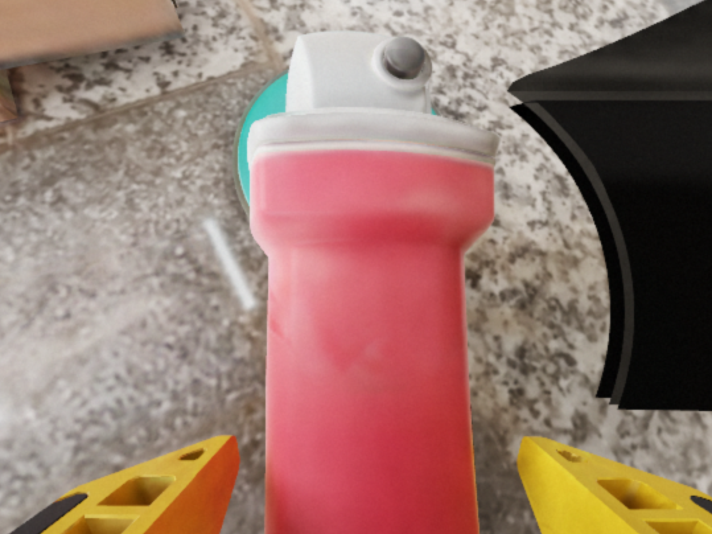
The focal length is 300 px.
- camera depth of the point at [589, 99]: 1.4 cm.
- the point at [262, 520] distance from the point at [503, 513]: 11.6 cm.
- closer: the point at [603, 21] or the point at [686, 436]: The point at [686, 436].
- measured depth of the red angle grinder at [385, 405]: 7.2 cm.
- the point at [262, 520] to the point at [389, 295] depth separation: 5.7 cm.
- depth to the point at [36, 365]: 14.0 cm.
